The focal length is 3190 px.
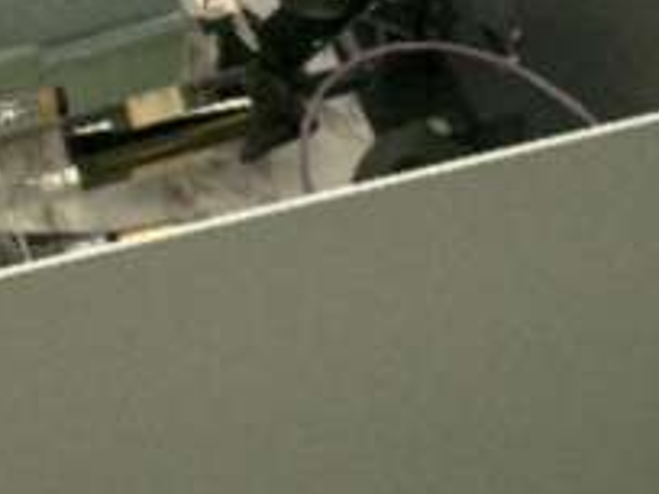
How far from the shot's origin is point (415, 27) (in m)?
3.01

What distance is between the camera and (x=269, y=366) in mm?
1856

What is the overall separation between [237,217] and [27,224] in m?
1.27

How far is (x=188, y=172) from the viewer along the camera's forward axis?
3040 mm

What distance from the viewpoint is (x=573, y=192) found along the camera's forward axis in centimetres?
182.6

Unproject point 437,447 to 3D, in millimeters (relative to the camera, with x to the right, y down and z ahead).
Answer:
(67, 124, 1975)

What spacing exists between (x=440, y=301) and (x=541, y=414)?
157 millimetres

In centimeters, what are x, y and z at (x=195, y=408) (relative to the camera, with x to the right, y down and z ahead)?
(-7.8, 9.4, 186.2)

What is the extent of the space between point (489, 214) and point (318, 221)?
108 millimetres

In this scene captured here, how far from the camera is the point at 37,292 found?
1.74m

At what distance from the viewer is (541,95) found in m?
3.11

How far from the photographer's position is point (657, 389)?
2.01 m

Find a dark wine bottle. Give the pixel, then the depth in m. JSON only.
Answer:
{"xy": [172, 121], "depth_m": 2.930}

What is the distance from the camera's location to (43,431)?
6.007ft
